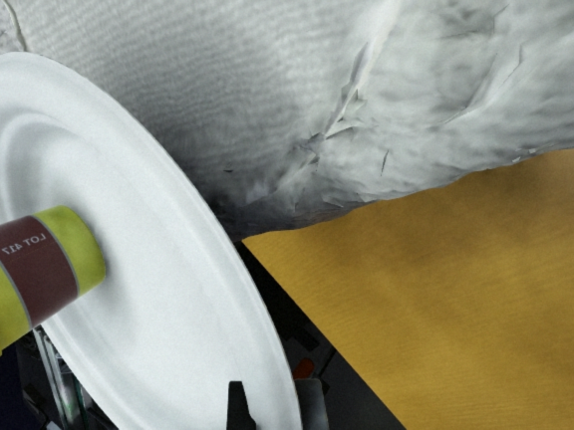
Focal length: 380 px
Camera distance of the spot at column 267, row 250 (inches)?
15.0 in
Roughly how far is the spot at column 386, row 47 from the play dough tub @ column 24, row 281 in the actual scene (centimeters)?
13.0 cm
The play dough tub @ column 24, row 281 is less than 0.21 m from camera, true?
Yes
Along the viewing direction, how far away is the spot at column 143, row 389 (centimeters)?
17.6 cm
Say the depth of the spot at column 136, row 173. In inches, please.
3.1 in
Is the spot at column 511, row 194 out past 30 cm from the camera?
No
